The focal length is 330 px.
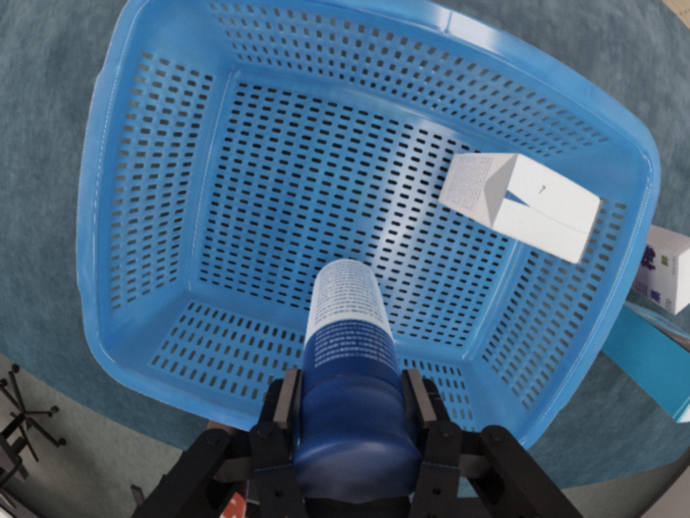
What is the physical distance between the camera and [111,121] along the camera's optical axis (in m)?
0.139

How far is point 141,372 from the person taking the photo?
0.187 meters

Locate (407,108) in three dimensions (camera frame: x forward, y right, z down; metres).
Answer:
(0.226, 0.047, -0.112)

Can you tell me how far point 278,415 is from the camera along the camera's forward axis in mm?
114

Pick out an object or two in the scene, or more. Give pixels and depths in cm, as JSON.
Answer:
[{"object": "blue-and-white cylindrical container", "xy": [338, 317], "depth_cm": 16.3}, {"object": "white milk carton", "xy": [555, 216], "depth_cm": 14.7}, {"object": "blue basket", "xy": [153, 323], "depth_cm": 22.7}]

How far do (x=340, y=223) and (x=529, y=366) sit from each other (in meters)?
0.190

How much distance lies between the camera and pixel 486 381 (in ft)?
0.865

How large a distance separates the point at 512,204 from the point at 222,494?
176 mm

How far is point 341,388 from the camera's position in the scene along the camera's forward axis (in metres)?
0.116

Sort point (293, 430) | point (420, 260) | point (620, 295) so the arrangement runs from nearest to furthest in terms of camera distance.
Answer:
point (293, 430)
point (620, 295)
point (420, 260)

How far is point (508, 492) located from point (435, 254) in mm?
202

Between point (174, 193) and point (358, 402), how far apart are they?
200 mm

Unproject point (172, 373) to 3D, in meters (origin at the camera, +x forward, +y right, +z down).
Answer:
(0.198, -0.119, 0.079)

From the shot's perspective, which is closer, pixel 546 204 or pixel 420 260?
pixel 546 204

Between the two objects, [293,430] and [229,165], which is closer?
[293,430]

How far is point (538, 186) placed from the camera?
143 millimetres

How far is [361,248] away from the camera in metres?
0.262

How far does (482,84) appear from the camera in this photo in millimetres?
159
